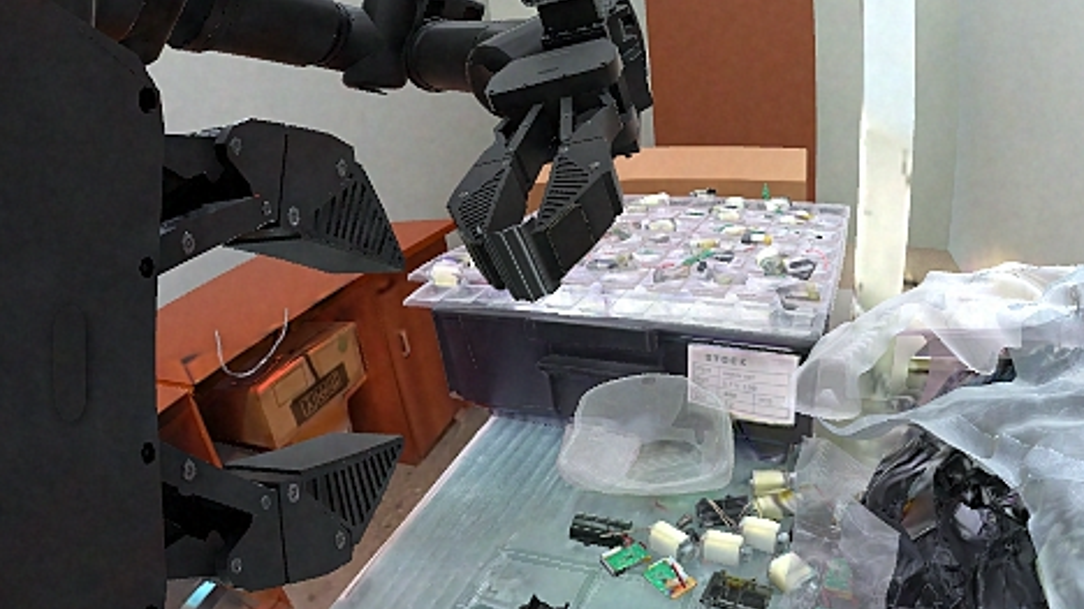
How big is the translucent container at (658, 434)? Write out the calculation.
Physical span ≈ 11.1 cm
Opposite edges: (570, 435), (731, 435)
Span in the image = 731 - 570 = 161 px
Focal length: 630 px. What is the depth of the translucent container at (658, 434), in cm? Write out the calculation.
Depth = focal length * physical span / span in the image = 630 * 11.1 / 161 = 43.4 cm
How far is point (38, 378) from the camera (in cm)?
4.8
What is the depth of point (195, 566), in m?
0.097
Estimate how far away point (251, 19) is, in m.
0.438
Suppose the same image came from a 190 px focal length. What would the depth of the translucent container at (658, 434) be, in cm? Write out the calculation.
Depth = focal length * physical span / span in the image = 190 * 11.1 / 161 = 13.1 cm
